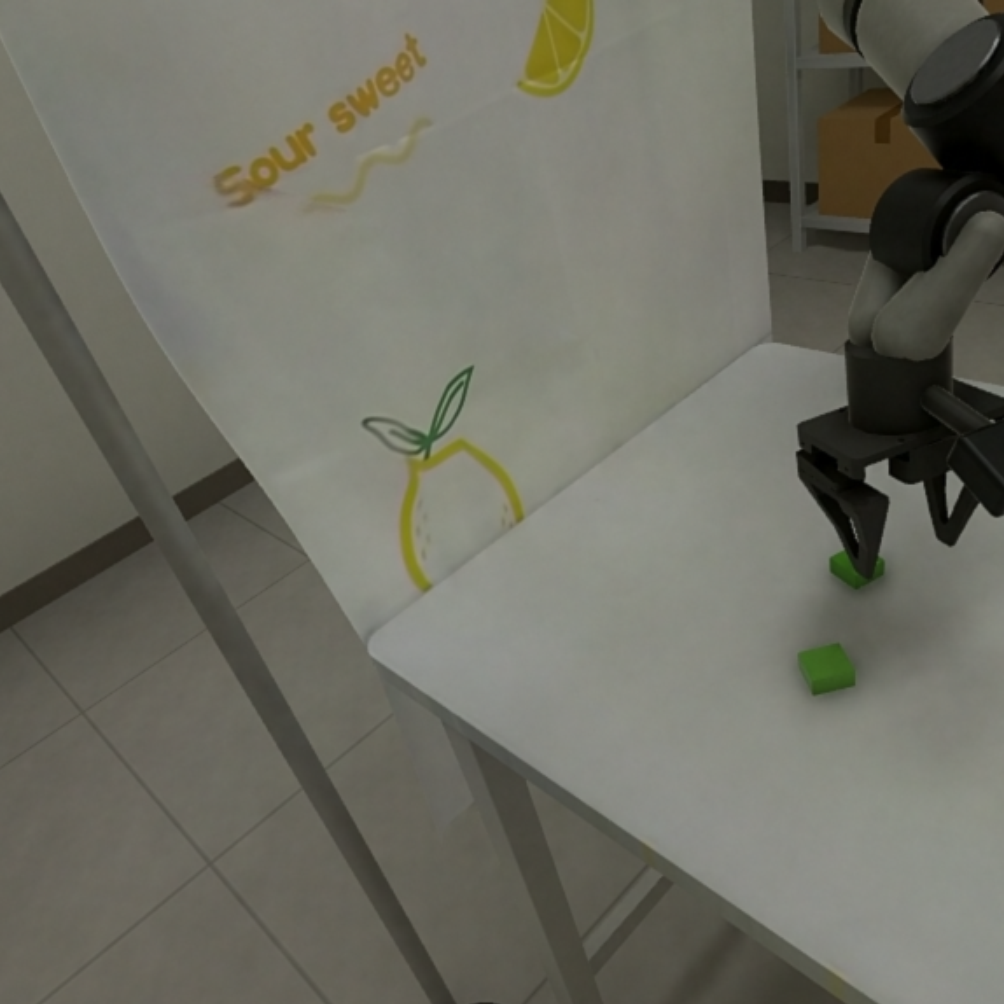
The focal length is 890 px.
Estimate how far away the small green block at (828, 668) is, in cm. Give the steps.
Real span ~ 3.3 cm
Endpoints: (801, 675), (851, 663)
Span in pixels = sqrt((851 - 801)**2 + (675 - 663)**2) = 51 px
Depth = focal length * real span / span in pixels = 890 * 3.3 / 51 = 57.6 cm
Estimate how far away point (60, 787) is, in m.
1.74
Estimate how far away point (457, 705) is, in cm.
65.2
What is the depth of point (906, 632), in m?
0.62
